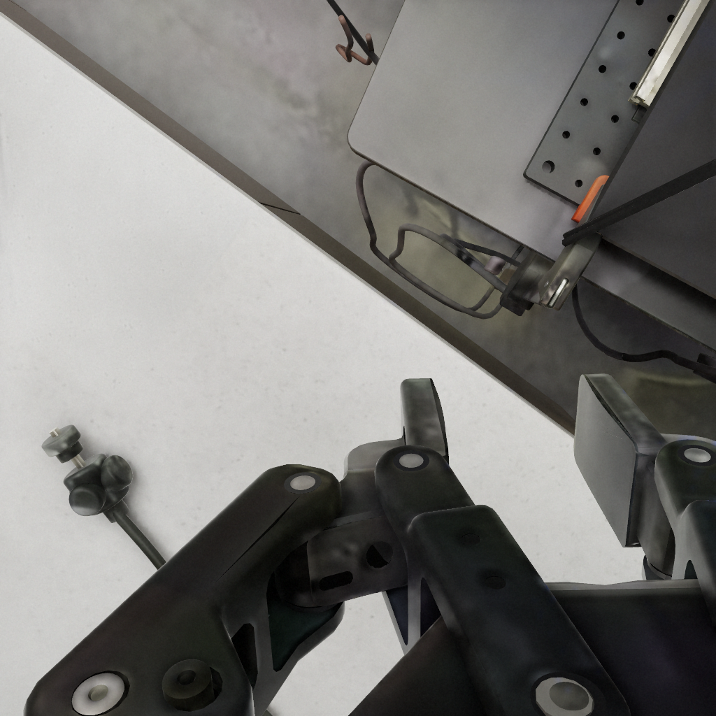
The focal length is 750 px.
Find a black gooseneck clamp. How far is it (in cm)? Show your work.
Pixel: (110, 485)
Opposite edges: (95, 515), (129, 465)
Size in the image = √((129 - 95)² + (515 - 465)²) = 60 px
Physical size ≈ 4.0 cm
Depth = focal length × physical size / size in the image = 750 × 4.0 / 60 = 50.0 cm
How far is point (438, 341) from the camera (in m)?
0.517
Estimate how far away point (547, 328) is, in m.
1.372
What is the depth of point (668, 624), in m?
0.090
